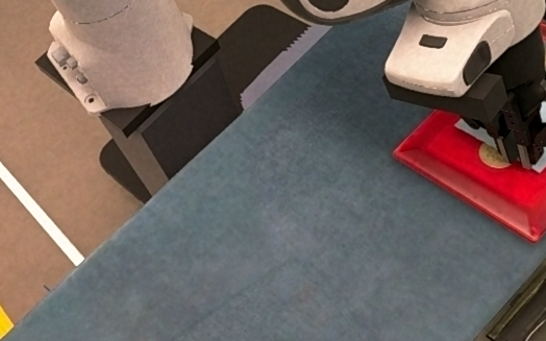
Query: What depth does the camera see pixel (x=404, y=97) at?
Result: 574 millimeters
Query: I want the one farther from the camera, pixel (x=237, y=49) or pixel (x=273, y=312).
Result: pixel (x=237, y=49)
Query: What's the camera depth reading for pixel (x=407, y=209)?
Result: 699 millimeters
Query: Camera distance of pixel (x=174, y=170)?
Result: 911 millimeters
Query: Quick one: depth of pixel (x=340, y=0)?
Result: 506 millimeters
